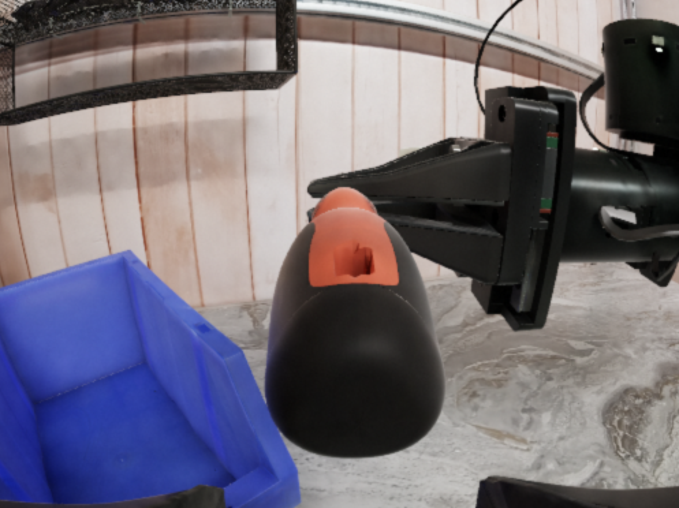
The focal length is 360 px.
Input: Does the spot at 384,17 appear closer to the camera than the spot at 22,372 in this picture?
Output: no
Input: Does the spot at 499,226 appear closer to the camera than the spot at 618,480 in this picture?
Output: yes
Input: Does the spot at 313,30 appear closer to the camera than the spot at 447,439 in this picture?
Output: no
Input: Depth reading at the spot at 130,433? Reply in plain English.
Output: The distance between the lens and the spot at 130,433 is 22.3 cm.
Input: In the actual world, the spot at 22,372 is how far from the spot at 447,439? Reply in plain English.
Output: Measured in 3D, the distance from the spot at 22,372 to the spot at 447,439 is 35.7 cm.
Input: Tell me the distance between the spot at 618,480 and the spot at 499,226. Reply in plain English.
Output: Straight-line distance, the spot at 618,480 to the spot at 499,226: 22.8 cm.
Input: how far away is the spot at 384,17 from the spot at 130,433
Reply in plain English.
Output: The direct distance between the spot at 130,433 and the spot at 384,17 works out to 50.2 cm.
